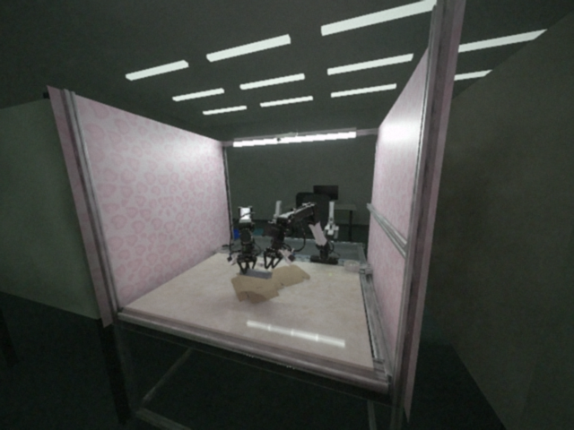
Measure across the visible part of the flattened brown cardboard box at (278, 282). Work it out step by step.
Actual size: about 44.2 cm
Edge pixels: (234, 289), (310, 278)
Apparent size = sqrt((310 - 234)^2 + (289 - 278)^2) = 77 px
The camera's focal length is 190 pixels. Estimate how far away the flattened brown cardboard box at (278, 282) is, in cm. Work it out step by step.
Depth = focal length * actual size / apparent size = 190 * 44.2 / 77 = 109.1 cm
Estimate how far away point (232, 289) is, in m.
1.027
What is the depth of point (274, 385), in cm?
124.8
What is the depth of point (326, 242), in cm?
128.7
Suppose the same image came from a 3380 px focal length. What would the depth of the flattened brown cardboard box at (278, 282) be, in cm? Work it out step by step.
Depth = focal length * actual size / apparent size = 3380 * 44.2 / 77 = 1940.2 cm
